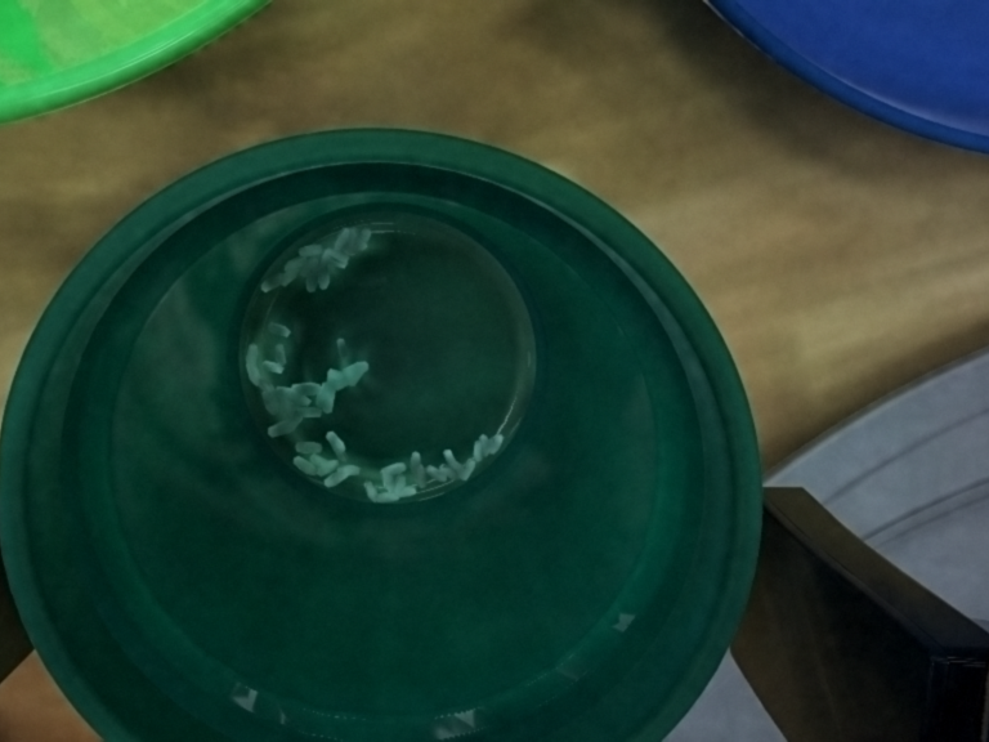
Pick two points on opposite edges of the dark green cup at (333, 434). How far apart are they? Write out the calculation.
Actual span: about 7.2 cm
Edge pixels: (0, 434), (756, 434)
Span in the image = 756 - 0 = 756 px
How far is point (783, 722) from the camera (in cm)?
8.8
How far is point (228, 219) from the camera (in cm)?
9.1
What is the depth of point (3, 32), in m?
0.107
